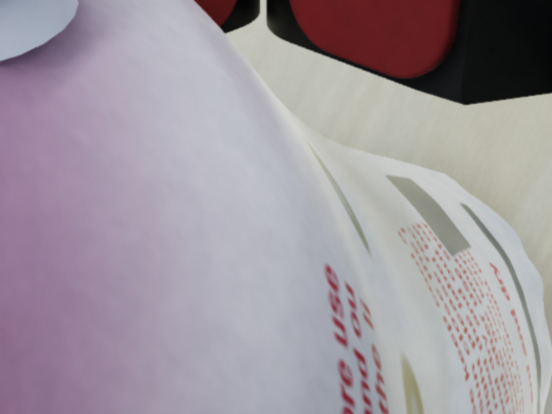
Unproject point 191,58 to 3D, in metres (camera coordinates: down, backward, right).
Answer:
(-0.016, -0.094, -0.009)

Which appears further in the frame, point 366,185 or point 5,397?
point 366,185

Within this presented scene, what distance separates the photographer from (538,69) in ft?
0.39

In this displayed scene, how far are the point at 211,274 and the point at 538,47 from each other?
6.0 centimetres

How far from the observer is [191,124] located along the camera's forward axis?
0.298 feet

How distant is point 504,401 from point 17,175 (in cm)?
12.1

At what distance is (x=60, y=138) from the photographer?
82 mm

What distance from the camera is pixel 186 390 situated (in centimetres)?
8.8

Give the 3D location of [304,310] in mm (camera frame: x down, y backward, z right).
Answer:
(12, -96, 3)

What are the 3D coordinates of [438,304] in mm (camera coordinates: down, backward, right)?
(18, -158, 30)

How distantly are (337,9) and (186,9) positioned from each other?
3.2cm

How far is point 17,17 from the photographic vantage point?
77mm

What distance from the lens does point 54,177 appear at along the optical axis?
8.1 centimetres

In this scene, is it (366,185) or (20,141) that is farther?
(366,185)

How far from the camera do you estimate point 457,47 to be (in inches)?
4.53

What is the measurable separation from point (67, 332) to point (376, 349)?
41 millimetres

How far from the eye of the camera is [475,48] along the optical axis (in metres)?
0.12

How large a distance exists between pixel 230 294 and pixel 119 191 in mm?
16

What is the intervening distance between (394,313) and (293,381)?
1.36 inches

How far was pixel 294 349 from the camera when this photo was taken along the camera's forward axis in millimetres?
94
